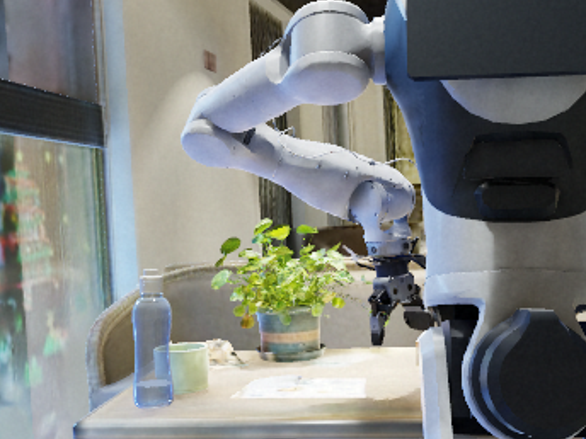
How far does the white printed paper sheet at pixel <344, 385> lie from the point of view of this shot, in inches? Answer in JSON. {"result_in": 61.9}
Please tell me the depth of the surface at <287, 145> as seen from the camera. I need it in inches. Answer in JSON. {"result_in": 56.9}
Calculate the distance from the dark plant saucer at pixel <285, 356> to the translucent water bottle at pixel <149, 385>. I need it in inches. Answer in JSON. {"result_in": 17.4}
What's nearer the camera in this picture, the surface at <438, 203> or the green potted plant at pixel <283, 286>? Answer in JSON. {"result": "surface at <438, 203>"}
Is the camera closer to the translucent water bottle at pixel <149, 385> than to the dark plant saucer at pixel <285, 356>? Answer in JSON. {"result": true}
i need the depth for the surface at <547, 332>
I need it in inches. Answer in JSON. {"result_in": 37.8}
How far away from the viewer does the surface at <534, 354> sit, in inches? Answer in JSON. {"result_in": 37.7}
